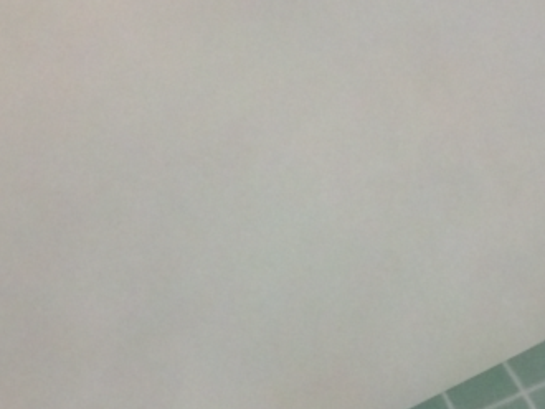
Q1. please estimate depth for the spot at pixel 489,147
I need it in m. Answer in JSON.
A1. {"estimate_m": 0.444}

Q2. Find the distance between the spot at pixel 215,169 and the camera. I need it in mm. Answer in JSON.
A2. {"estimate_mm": 414}

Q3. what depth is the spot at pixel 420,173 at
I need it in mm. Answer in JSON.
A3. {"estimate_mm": 442}

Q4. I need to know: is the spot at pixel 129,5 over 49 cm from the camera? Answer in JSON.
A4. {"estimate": false}

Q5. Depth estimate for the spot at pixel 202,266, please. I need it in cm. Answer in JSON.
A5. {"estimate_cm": 44.1}

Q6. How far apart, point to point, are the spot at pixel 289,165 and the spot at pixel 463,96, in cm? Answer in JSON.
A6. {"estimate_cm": 10.2}

